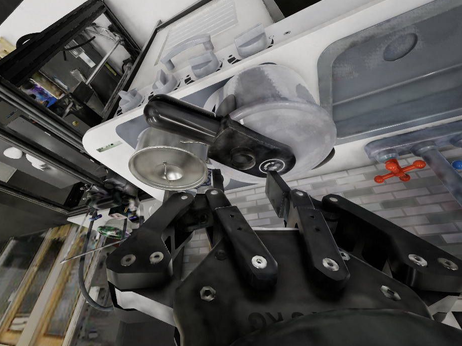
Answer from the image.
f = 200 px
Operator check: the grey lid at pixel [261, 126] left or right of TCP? right
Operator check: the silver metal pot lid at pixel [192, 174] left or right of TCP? left
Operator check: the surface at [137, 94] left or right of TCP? left
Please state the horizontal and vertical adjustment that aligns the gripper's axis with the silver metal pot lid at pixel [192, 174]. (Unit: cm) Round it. left: 5 / down: 5
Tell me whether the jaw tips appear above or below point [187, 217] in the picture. above
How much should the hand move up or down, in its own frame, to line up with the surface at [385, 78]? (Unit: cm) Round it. up: 9
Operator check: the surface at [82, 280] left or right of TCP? left
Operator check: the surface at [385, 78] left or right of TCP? right
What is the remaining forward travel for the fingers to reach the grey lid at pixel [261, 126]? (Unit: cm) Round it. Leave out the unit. 2
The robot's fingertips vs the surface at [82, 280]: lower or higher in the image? higher
